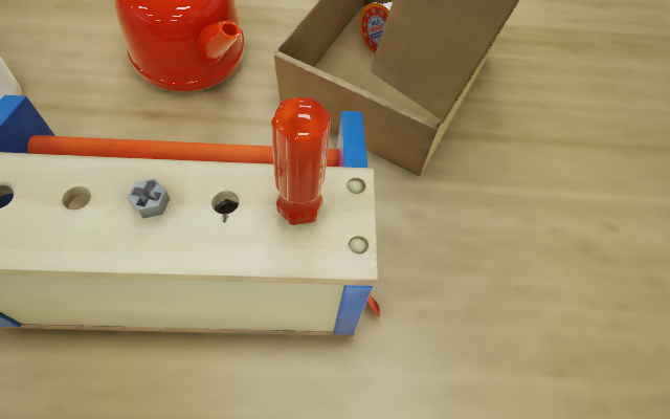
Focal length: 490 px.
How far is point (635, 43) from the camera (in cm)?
53.2
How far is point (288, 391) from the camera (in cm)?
34.0
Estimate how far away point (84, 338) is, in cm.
34.8
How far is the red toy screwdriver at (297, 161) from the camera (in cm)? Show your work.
Real size ≈ 2.4 cm
Edge pixels: (273, 161), (326, 161)
Size in pixels = 326 − 273 = 53 px
Depth = focal length × real size / size in pixels = 490 × 2.4 / 53 = 22.2 cm
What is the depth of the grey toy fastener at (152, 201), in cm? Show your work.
Real size ≈ 2.2 cm
Edge pixels: (134, 183), (163, 212)
Size in pixels = √((163 − 134)² + (212 − 183)²) = 41 px
Depth = focal length × real size / size in pixels = 490 × 2.2 / 41 = 26.3 cm
